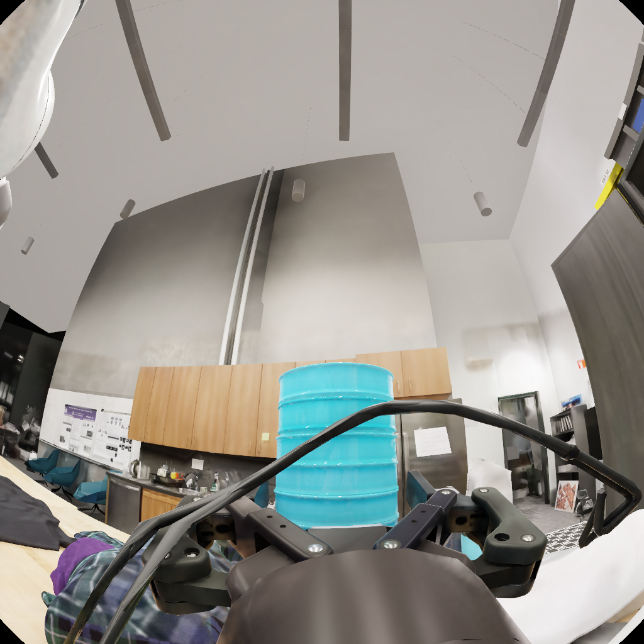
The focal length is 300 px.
<question>What's the spatial distance between the light blue cup at (317, 383) and the spot at pixel (356, 600)? In cm, please. Digits only.</question>
<answer>12.2</answer>
<question>What depth does the camera see the light blue cup at (317, 383) at? In cm, please. Digits only.</question>
<answer>15.7</answer>
<question>Is the spot at pixel (356, 600) less than 8 cm out from the lens?</question>
<answer>Yes.</answer>
<question>whats closer to the camera the spot at pixel (277, 515) or the spot at pixel (299, 423)</question>
<answer>spot at pixel (277, 515)</answer>
<question>Which is more close to camera, the spot at pixel (208, 632) or the spot at pixel (476, 527)?</question>
<answer>spot at pixel (476, 527)</answer>
<question>Estimate depth: the spot at pixel (90, 567). In cm, please. Digits only.</question>
<answer>18.5</answer>
<question>dist the spot at pixel (277, 515) to the spot at pixel (476, 527)? In cm, please. Digits only.</question>
<answer>9.5</answer>
<question>How far is the spot at pixel (299, 423) to the spot at pixel (90, 567)? In cm, please. Digits only.</question>
<answer>33.7</answer>
